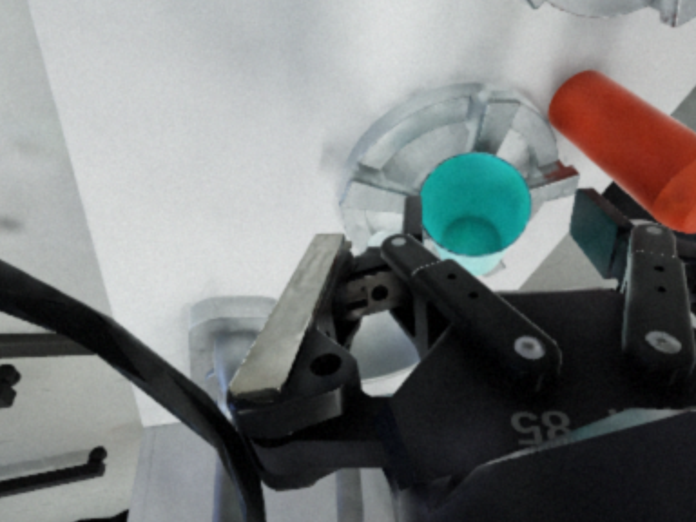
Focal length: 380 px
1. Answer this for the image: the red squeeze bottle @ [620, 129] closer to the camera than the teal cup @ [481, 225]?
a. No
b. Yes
b.
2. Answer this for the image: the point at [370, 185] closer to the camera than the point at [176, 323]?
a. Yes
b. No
a.
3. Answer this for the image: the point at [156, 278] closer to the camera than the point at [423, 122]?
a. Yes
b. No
b.
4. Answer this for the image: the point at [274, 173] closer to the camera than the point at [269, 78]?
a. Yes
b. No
b.
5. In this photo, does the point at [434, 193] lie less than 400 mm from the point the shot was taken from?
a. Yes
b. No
a.
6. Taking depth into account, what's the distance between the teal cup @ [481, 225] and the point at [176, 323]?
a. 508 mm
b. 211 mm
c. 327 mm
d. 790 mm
b.
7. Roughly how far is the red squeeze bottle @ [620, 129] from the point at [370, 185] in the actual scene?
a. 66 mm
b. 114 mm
b.
